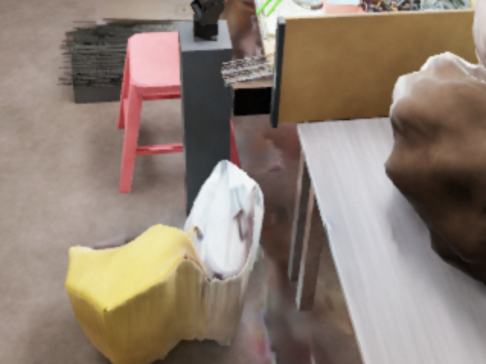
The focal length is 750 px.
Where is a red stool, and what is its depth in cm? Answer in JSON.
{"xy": [156, 78], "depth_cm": 246.0}
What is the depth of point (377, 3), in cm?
226.2
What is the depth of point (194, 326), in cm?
216.4
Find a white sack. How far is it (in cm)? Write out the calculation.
Pixel: (223, 256)
Edge pixels: (223, 160), (223, 345)
Size in the image = 345 - 160 = 185 px
Actual size: about 55.6 cm
Depth = focal length * actual size / size in the image = 750 * 55.6 / 185 = 225.4 cm
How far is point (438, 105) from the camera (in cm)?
150.6
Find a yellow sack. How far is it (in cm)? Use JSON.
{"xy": [108, 288], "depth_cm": 191.7}
